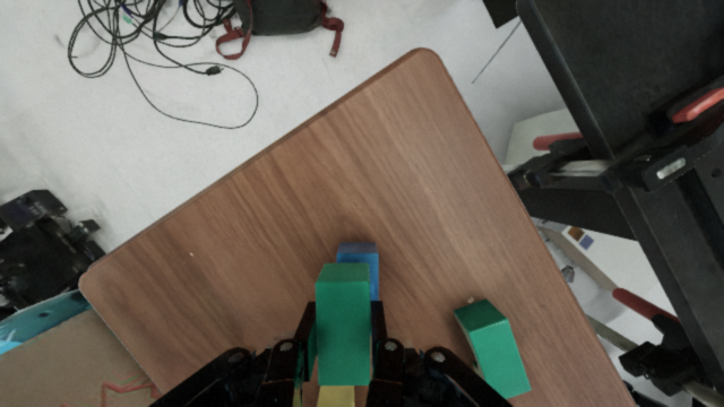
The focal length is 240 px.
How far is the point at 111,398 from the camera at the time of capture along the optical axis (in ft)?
0.64

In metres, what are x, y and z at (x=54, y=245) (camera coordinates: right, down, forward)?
(-1.091, 0.151, 0.867)

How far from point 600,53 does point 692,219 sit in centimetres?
15.9

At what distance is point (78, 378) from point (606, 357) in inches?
16.63

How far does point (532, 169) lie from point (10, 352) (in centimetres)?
45.0

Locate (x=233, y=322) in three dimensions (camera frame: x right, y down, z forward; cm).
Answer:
(-10.6, 9.8, 20.1)

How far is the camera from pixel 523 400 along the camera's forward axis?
0.21 metres

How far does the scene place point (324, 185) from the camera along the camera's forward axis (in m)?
0.19

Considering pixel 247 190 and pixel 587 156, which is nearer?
pixel 247 190

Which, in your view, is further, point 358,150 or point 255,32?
point 255,32

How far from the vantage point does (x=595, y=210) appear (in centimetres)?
36.1

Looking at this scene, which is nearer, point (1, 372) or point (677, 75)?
point (1, 372)

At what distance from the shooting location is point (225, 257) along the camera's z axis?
0.639ft

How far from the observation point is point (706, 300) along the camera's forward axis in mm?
212

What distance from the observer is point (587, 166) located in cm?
20.7

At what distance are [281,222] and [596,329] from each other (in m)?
0.45

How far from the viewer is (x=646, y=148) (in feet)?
0.57

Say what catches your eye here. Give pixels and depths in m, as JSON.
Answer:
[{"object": "grey rucksack", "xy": [276, 18], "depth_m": 0.801}, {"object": "green rectangular block", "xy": [336, 367], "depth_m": 0.131}, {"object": "green arch block", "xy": [505, 363], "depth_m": 0.173}]
